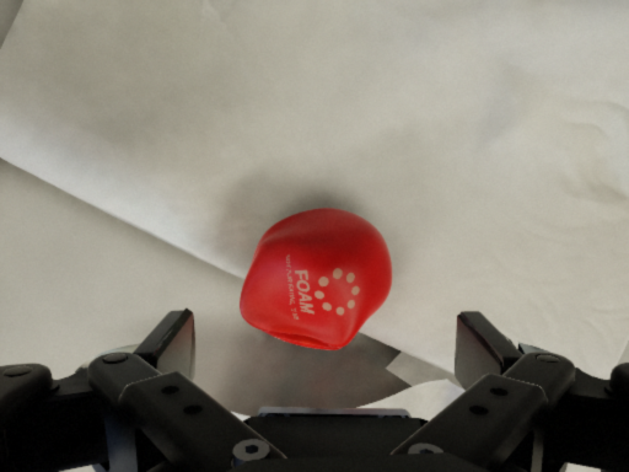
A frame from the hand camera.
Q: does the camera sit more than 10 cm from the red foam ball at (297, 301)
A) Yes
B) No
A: A)
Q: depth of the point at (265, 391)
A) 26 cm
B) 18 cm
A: A)
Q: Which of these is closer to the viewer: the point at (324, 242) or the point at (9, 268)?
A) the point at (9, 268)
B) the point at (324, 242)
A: B)
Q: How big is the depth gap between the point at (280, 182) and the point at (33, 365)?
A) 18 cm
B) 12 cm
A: B)
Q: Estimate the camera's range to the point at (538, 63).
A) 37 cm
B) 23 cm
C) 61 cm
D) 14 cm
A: B)
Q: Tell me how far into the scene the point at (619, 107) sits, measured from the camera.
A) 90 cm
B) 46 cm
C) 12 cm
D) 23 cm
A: D)
